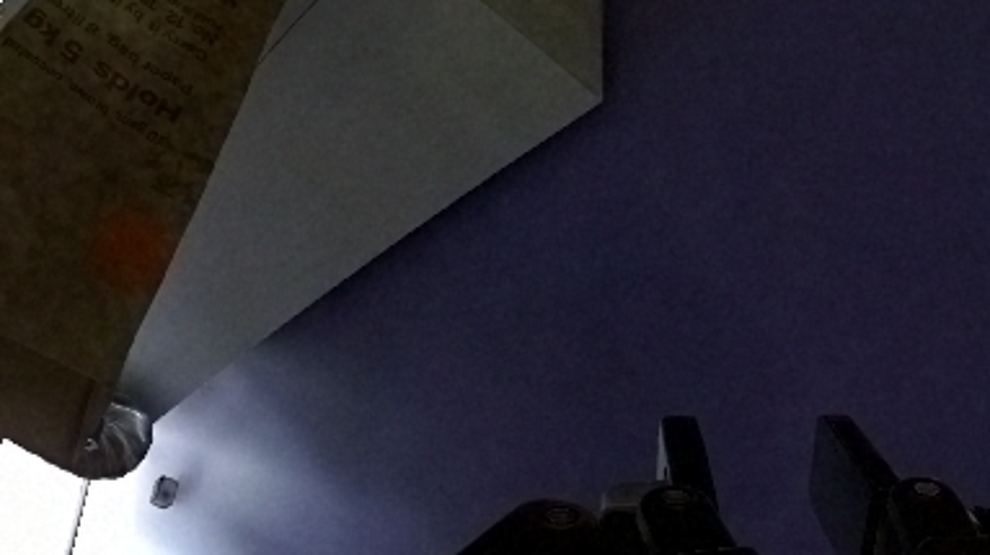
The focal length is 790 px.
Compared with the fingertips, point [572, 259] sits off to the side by five centimetres left.
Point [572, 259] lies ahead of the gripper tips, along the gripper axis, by forty-two centimetres.
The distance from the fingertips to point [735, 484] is twenty-three centimetres.
